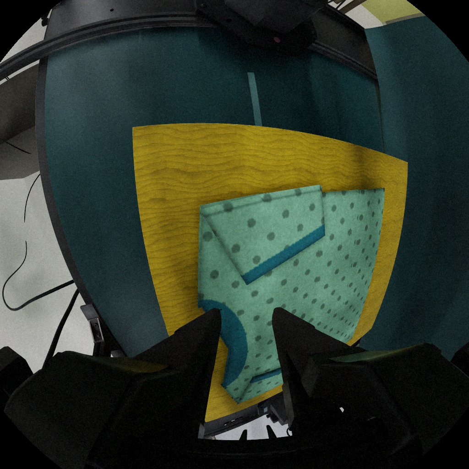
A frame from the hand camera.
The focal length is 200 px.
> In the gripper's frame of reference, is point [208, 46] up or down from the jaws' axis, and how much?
29.6 cm up.
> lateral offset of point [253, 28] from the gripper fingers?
1.9 cm right.
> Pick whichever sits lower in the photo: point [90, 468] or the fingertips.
Point [90, 468].
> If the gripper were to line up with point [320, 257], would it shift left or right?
Right.
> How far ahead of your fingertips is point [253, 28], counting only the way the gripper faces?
10.1 cm.
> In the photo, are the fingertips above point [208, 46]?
No.
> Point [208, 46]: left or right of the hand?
Left.
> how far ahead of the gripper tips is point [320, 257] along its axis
13.0 cm.
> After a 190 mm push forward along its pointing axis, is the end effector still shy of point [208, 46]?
No.
